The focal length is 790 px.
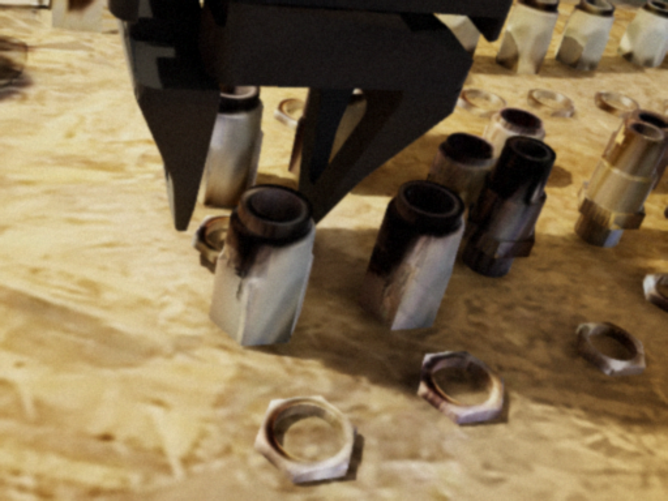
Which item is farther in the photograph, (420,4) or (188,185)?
(188,185)

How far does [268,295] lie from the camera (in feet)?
0.751

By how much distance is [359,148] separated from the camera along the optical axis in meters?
0.235

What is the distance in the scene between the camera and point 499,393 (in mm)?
240

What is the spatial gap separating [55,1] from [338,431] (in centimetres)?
27.0

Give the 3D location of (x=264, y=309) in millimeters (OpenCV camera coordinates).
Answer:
(-20, 17, 232)

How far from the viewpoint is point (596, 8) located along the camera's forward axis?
46.8 cm

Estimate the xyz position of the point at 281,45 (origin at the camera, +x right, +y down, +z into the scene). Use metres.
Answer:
(-0.013, -0.049, 0.190)

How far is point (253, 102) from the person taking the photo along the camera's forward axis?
27.8 centimetres

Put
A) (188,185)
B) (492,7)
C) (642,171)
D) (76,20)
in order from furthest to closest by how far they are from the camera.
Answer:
(76,20) → (642,171) → (188,185) → (492,7)

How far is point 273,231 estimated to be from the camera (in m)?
0.218

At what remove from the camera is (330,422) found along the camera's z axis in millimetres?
221

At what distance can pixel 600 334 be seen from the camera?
0.918 ft

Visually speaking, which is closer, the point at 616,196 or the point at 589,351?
the point at 589,351

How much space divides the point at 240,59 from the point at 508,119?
0.187 m

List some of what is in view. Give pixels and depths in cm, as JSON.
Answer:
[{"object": "lock ring", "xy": [205, 248], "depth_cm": 26.8}, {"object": "dark bushing", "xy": [492, 240], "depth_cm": 28.0}, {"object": "metal bushing", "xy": [611, 210], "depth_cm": 31.3}]

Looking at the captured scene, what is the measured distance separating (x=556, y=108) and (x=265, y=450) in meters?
0.285

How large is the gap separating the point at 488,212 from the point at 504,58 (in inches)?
8.44
